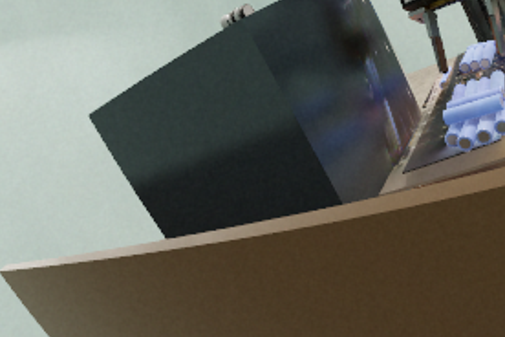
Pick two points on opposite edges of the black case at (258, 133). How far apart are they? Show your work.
Actual span: about 40.7 cm
Edge pixels: (137, 194), (400, 62)
Apparent span = sqrt((400 - 137)^2 + (194 - 62)^2) = 294 px
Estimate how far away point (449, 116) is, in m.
0.506
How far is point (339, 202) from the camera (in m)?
0.486
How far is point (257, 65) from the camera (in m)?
0.452
